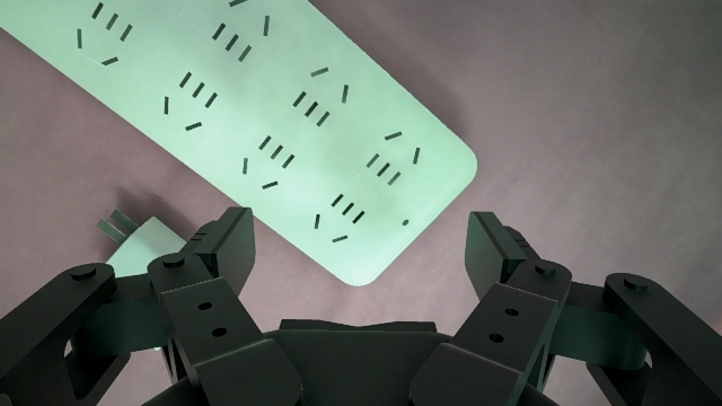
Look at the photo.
In the actual world, point (x=367, y=175) is how far from point (x=292, y=360)?
132 millimetres

Report the depth value at point (x=417, y=213).
208 millimetres

Point (x=295, y=38): less than 320 millimetres from camera? Return a boolean.
True

Verify: point (x=292, y=360) has smaller depth from the camera than point (x=367, y=175). Return a boolean.
True

Figure out whether point (x=703, y=351) or point (x=344, y=100) is nearer the camera.
Point (x=703, y=351)

Is point (x=507, y=327) at less than 40 millimetres from the camera? Return a boolean.
False

How much distance lies between point (x=703, y=351) and point (x=295, y=38), point to point?
165 millimetres

